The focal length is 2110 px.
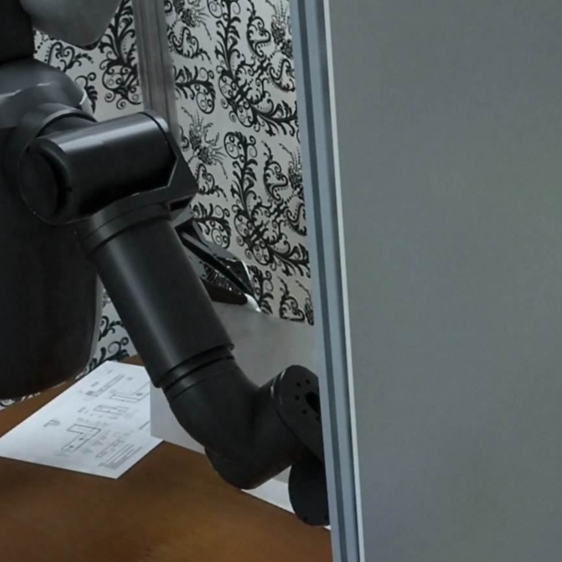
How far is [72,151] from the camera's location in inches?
77.56

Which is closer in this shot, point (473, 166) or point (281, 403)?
point (473, 166)

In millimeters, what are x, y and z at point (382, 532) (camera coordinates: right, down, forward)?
(79, 196, 1645)

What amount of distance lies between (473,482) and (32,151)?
56.1 centimetres

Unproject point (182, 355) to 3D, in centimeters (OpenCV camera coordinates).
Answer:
(-9.1, 6.8, 193.7)

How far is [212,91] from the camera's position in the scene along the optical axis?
2.88m

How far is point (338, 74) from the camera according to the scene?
1.49 meters

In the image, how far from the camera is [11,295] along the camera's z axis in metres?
2.12

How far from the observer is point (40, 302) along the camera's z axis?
2.13 metres

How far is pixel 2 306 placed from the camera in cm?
212.5

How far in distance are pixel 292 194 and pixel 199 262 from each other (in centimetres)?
34.0

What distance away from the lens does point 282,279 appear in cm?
288.9

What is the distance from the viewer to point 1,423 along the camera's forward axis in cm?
280.9

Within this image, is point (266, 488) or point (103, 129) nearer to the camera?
point (103, 129)

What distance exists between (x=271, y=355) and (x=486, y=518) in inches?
30.68

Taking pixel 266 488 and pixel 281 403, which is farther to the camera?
pixel 266 488

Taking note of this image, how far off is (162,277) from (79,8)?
34.1 centimetres

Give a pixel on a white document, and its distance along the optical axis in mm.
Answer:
(111, 443), 2720 mm
